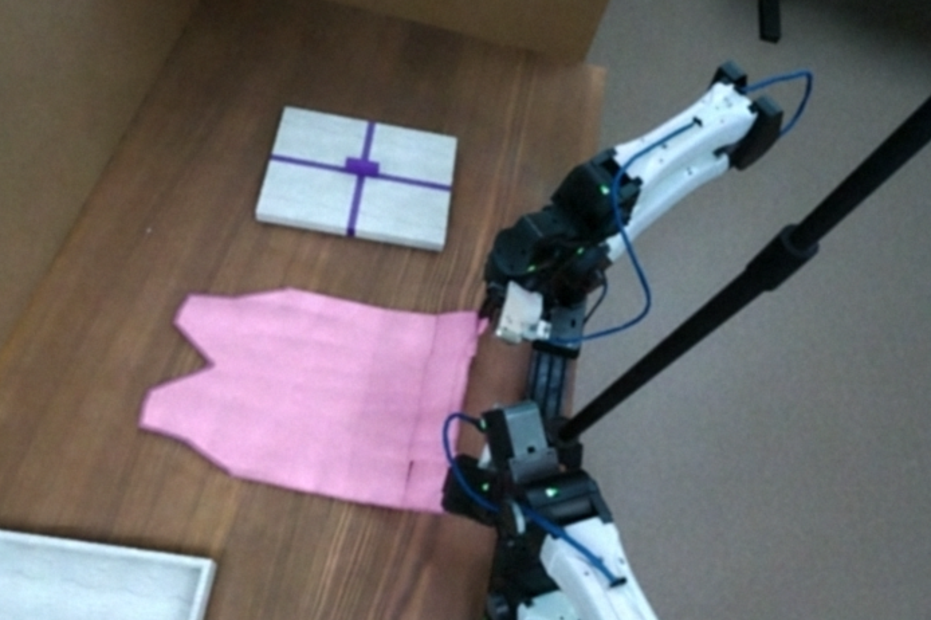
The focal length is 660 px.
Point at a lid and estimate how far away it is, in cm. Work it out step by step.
Position in the image: (344, 159)
Opposite edges: (269, 163), (449, 193)
Span in the image = sqrt((449 - 269)^2 + (193 - 163)^2) = 182 px
True span ≈ 30.3 cm
Depth = focal length * true span / span in the image = 660 * 30.3 / 182 = 109.9 cm
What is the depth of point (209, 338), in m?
0.971
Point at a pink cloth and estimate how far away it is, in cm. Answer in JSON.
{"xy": [255, 408], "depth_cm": 93.6}
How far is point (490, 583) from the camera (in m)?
0.862
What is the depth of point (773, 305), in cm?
208.6
